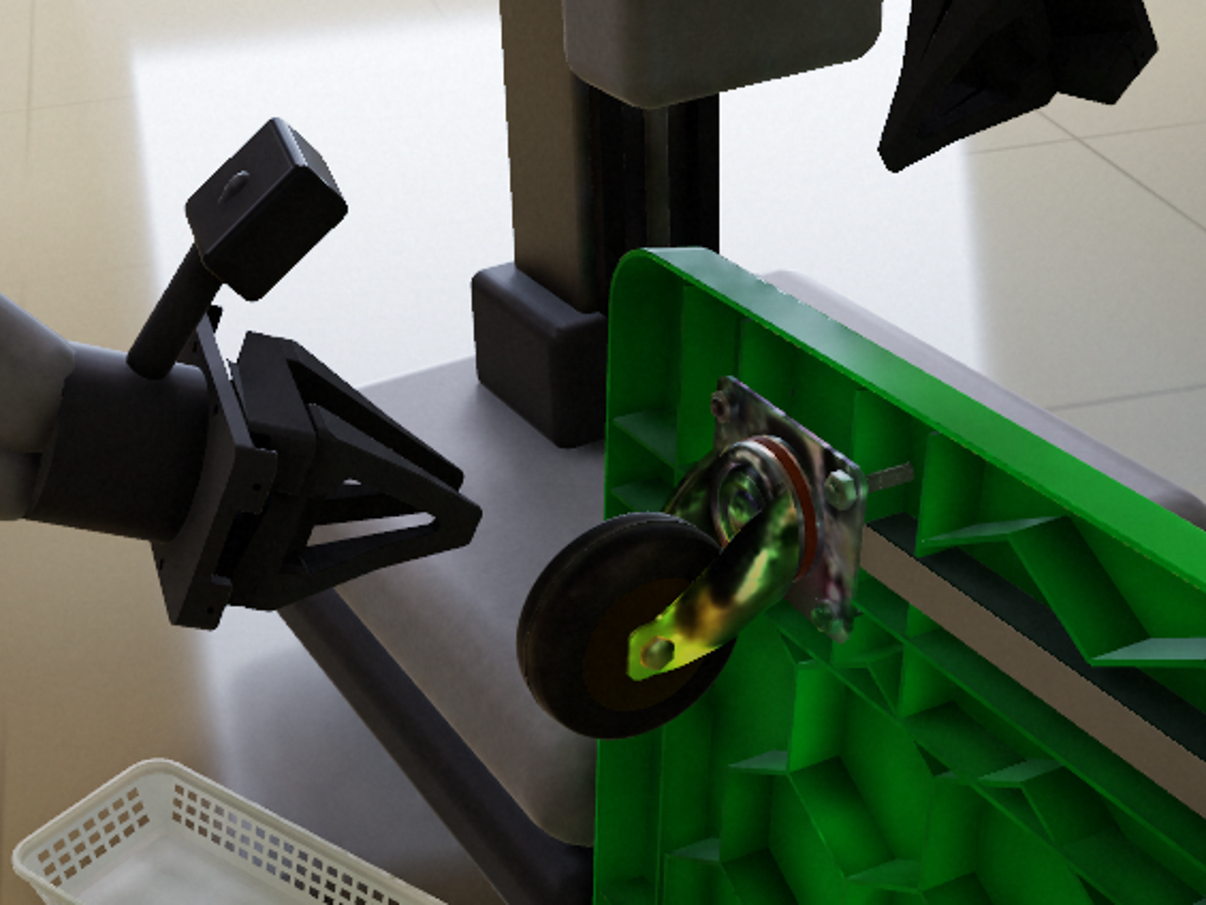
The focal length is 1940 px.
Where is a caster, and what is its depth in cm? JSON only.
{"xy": [645, 634], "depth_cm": 74.0}
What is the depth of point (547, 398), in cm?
124.7
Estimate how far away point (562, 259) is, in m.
1.237
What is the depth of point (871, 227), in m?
2.042
